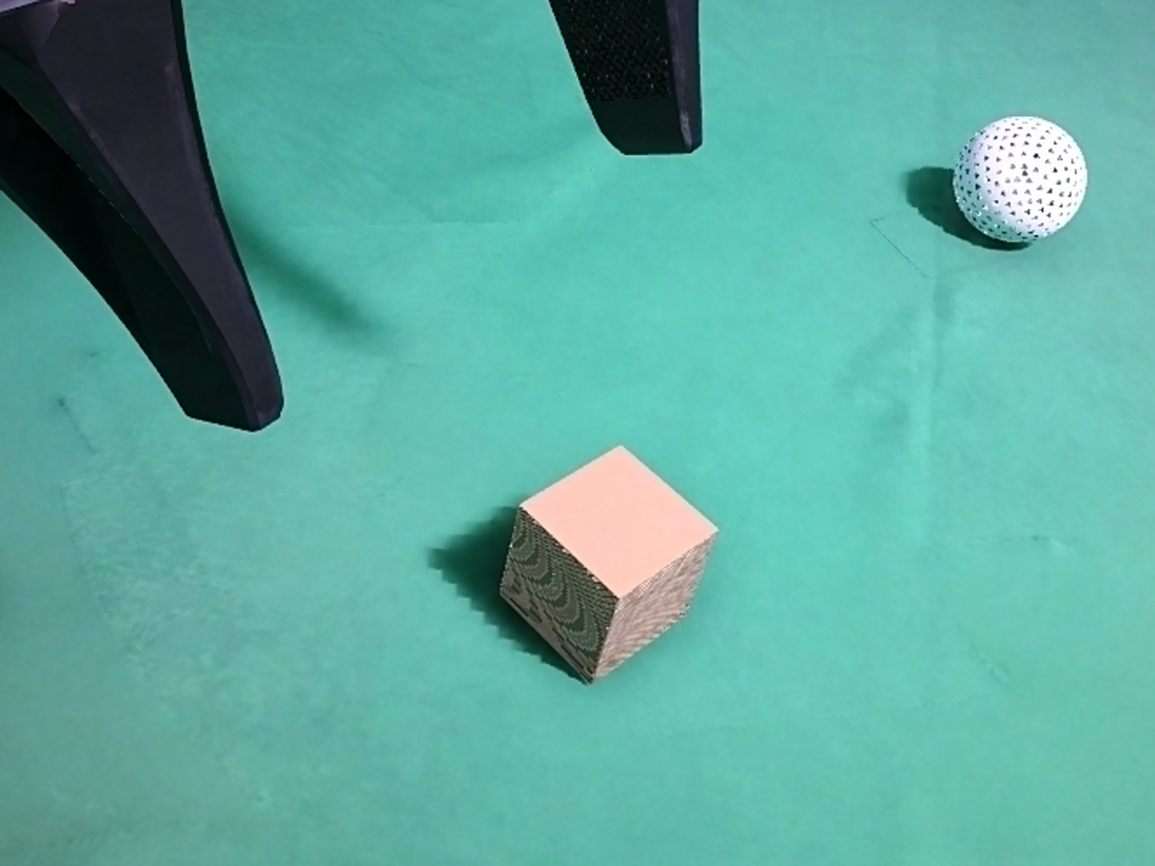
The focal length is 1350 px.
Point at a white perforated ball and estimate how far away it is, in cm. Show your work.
Position in the image: (1044, 225)
Opposite edges: (955, 179), (1084, 179)
Size in pixels = 1084 − 955 = 129 px
Actual size ≈ 4.2 cm
Depth = focal length × actual size ÷ size in pixels = 1350 × 4.2 ÷ 129 = 44.0 cm
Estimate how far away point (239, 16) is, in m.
0.47
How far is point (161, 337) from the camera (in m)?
0.20
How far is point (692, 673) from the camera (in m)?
0.29
